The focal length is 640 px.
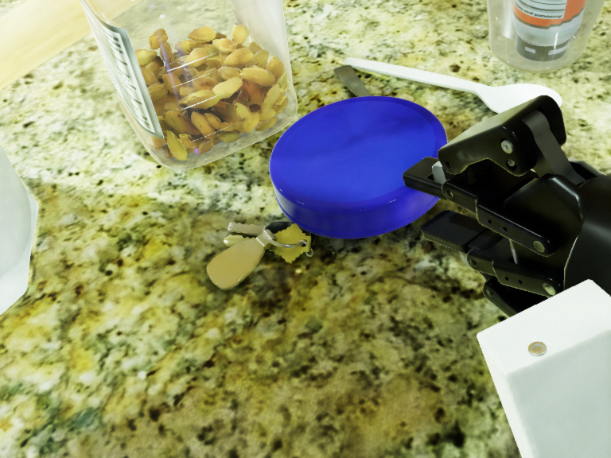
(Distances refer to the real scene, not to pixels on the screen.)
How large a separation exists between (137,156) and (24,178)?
3.31 inches

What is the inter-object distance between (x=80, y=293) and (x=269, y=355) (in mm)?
129

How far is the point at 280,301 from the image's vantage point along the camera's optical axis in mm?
372

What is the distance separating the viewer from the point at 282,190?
0.390 m

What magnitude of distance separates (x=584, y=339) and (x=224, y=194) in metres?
0.304

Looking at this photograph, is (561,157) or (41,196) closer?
(561,157)

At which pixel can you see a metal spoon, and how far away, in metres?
(352,83), 0.498 metres

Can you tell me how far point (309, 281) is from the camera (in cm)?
38.0

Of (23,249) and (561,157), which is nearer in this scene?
(561,157)

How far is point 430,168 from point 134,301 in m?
0.190

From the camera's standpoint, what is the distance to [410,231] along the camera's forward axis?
39.7 centimetres

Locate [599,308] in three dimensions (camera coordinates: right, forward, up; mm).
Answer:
(79, 173, -22)

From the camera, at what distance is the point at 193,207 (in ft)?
1.419

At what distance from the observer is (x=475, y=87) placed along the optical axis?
46.8 cm

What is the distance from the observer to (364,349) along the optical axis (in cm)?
34.5

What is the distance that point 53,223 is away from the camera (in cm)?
43.7

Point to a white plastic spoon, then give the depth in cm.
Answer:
(515, 95), 46.6 cm

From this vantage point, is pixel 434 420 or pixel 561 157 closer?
pixel 561 157

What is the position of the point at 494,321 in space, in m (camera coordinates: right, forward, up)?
(0.103, 0.348, -0.050)
